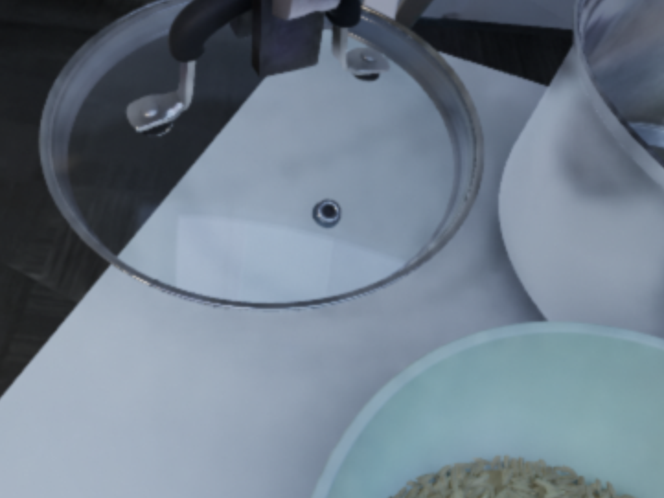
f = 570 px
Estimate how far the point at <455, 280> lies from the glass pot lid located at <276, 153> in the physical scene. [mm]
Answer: 106 mm
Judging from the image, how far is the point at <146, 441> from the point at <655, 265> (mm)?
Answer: 172 mm
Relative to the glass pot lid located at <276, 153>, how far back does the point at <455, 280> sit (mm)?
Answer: 66 mm
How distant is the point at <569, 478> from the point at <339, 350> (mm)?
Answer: 85 mm
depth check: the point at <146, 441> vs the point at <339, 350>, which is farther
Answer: The point at <339, 350>
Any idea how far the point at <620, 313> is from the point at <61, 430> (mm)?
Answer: 193 mm
